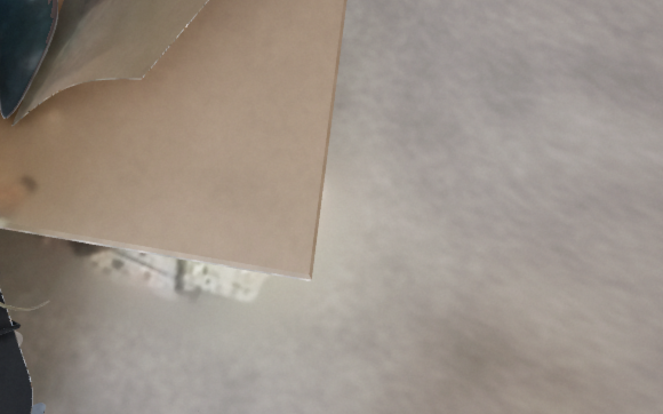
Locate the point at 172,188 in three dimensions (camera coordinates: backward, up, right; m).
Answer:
(-0.851, 0.018, -0.151)

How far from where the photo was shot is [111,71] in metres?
0.736

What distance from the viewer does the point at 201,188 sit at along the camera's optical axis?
0.857 m

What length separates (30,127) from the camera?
2.724 feet

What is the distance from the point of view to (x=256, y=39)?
89.4 cm

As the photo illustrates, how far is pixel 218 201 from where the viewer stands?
0.859m

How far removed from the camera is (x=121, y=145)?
2.778ft

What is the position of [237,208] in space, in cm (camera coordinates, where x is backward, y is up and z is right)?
(-86.2, -0.1, -9.0)

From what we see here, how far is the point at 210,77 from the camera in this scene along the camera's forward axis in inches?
34.52

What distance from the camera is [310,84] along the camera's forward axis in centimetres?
89.8

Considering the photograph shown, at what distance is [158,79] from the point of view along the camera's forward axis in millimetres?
865
